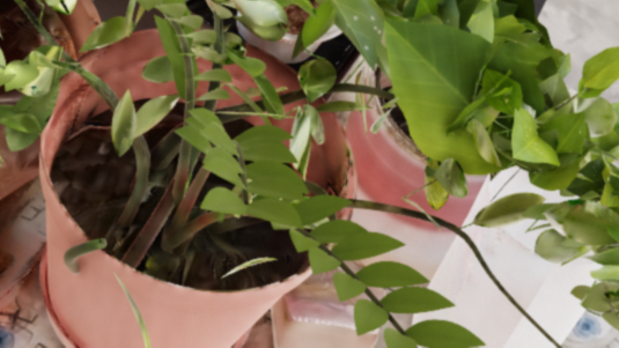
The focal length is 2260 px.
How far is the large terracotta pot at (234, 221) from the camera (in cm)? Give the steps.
Real size ≈ 28.9 cm
Edges: (46, 217), (386, 91)
Size in the image = sqrt((386 - 46)^2 + (217 - 91)^2) = 363 px
Depth = focal length * real size / size in the image = 2260 * 28.9 / 363 = 179.9 cm
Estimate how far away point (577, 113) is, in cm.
168.3
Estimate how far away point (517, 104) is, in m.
1.697
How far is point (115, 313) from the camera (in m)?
1.857
